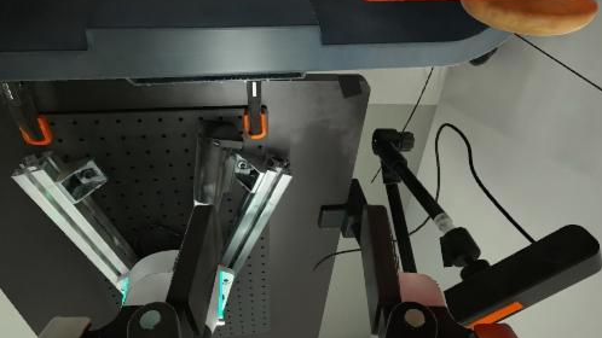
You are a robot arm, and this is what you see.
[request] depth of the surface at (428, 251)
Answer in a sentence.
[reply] Measured from the camera, the surface at (428, 251) is 1628 millimeters away.
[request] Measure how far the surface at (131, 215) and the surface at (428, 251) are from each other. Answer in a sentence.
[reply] The vector from the surface at (131, 215) to the surface at (428, 251) has a length of 1352 millimeters.
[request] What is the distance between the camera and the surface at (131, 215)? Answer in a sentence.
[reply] The surface at (131, 215) sits 592 millimeters from the camera.
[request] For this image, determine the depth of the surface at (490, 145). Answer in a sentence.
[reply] The z-distance from the camera to the surface at (490, 145) is 1145 millimeters.
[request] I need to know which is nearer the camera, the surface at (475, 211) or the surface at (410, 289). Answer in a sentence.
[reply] Between the surface at (475, 211) and the surface at (410, 289), the lens is nearest to the surface at (410, 289).
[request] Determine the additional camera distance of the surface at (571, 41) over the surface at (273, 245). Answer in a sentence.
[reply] The surface at (571, 41) is more remote from the camera than the surface at (273, 245) by 125 millimeters.
